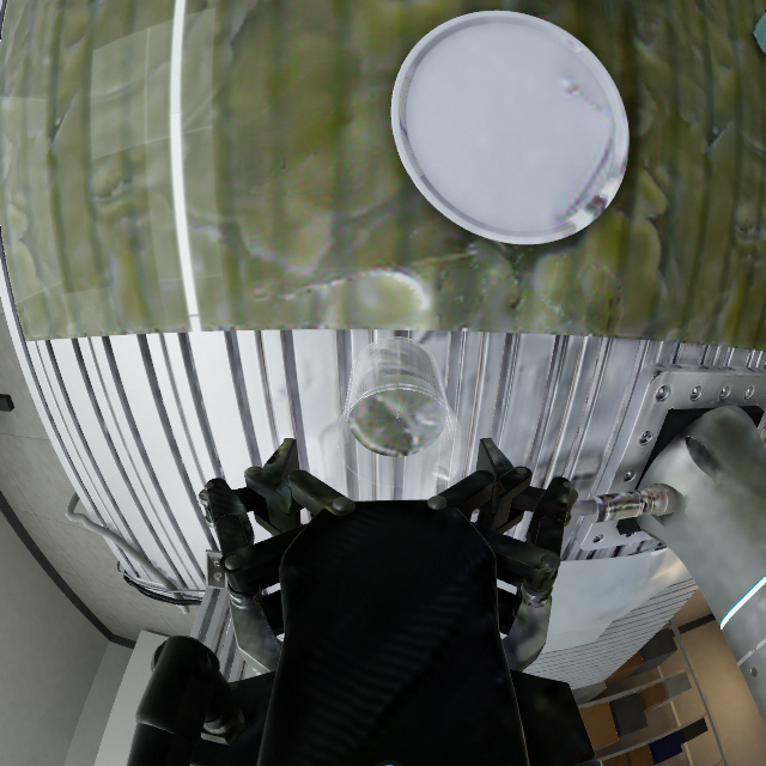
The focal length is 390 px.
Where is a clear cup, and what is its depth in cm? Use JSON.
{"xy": [399, 449], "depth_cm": 24.1}
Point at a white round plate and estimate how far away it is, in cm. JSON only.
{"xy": [473, 145], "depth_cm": 19.5}
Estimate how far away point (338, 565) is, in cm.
10.0
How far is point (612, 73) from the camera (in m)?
0.171
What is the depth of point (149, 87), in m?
0.177
